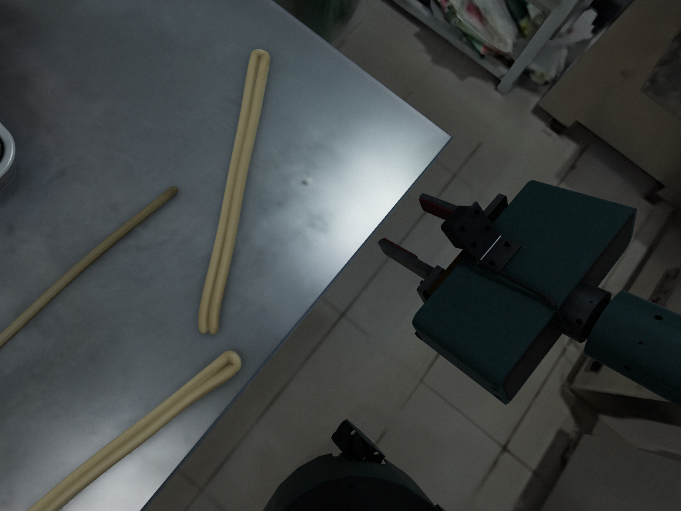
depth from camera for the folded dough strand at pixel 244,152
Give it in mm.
464 millimetres
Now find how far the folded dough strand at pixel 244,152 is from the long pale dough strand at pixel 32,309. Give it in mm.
269 millimetres
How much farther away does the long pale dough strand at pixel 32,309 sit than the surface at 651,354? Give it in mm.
187 millimetres
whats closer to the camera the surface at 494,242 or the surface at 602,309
the surface at 602,309
